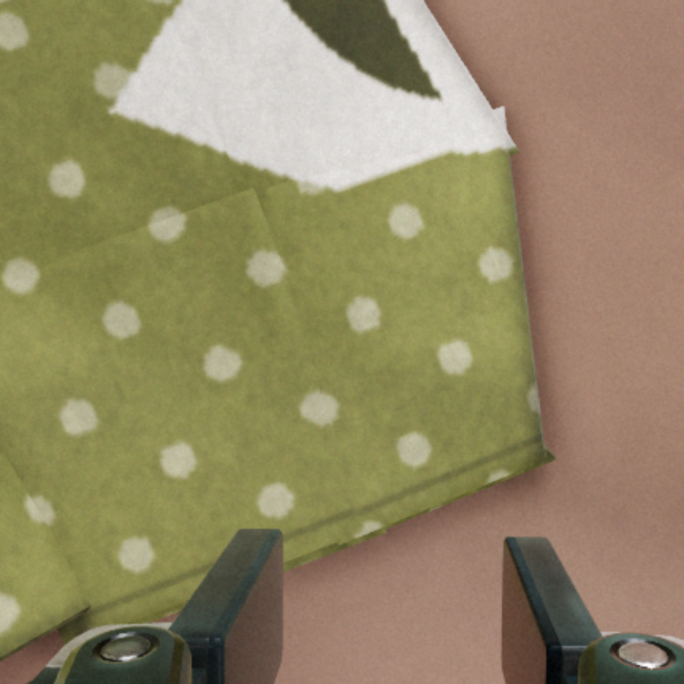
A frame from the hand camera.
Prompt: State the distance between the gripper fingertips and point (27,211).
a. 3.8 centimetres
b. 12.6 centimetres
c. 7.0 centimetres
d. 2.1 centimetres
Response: b

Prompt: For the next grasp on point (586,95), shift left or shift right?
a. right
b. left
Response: a

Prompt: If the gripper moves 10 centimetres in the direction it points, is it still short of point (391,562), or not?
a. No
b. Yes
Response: a

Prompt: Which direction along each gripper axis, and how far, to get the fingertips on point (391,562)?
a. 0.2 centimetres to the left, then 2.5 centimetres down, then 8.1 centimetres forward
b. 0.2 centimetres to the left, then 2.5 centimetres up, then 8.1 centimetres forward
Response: a

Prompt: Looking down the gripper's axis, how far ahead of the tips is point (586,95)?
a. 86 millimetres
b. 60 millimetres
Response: a

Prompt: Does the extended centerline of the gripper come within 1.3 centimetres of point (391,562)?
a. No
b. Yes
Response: a

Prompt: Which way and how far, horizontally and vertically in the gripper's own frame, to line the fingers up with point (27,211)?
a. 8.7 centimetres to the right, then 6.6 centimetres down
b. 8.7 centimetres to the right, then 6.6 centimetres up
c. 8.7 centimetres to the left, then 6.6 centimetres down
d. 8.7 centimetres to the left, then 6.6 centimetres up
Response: d

